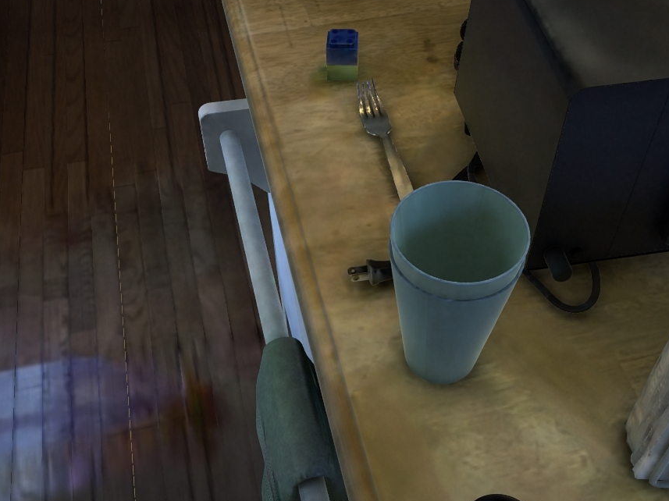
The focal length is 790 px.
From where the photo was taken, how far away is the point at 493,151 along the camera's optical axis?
26.42 inches

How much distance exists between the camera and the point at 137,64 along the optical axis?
7.699 ft

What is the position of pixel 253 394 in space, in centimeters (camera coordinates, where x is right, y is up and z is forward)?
(-16.7, -29.6, 161.5)

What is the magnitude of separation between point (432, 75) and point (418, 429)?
1.359ft

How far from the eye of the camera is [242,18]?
0.91m

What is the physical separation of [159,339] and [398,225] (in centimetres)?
128.0

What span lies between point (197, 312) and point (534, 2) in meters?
1.32

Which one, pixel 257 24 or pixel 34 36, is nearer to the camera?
pixel 257 24

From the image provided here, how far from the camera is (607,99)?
0.51m

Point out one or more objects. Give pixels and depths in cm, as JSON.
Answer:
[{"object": "black power cord", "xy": [595, 271], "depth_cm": 61.2}, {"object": "blue cup", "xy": [441, 218], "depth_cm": 54.6}, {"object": "fork", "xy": [397, 173], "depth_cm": 72.5}]

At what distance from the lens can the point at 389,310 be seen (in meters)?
0.64

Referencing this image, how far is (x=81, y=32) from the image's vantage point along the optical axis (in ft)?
8.06

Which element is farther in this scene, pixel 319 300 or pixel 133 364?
pixel 133 364

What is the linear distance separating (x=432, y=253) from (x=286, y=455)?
8.73 inches

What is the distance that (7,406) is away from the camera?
1.61m

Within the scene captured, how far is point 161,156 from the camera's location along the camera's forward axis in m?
2.08

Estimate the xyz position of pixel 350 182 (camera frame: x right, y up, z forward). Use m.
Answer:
(0.015, 0.063, 0.732)

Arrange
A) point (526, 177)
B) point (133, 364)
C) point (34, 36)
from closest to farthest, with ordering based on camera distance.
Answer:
point (526, 177)
point (133, 364)
point (34, 36)
